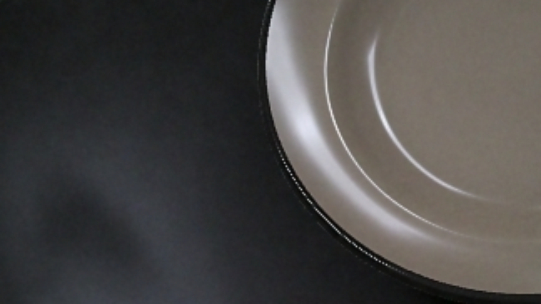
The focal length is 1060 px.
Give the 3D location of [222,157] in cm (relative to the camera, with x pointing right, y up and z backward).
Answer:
(-2.3, -0.3, -51.6)

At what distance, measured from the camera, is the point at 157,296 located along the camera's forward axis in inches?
19.54

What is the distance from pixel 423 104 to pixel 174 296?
145 millimetres

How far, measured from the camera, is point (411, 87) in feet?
1.554

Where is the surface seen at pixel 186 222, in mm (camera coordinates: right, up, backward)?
(-40, -34, -507)

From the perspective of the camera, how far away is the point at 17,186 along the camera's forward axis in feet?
1.762

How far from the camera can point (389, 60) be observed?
1.575 ft

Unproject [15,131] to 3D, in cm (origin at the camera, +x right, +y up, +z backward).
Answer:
(-12.9, 1.0, -55.0)

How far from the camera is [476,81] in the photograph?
0.469 m

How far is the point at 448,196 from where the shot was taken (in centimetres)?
44.6

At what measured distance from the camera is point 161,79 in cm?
54.1

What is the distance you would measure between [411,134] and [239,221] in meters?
0.094

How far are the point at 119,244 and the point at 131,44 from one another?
10.8cm

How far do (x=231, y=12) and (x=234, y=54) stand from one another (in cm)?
2.4

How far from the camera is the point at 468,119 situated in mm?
463

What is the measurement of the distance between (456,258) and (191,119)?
0.168m

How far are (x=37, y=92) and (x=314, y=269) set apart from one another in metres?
0.178

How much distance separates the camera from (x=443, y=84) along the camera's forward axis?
0.472 m
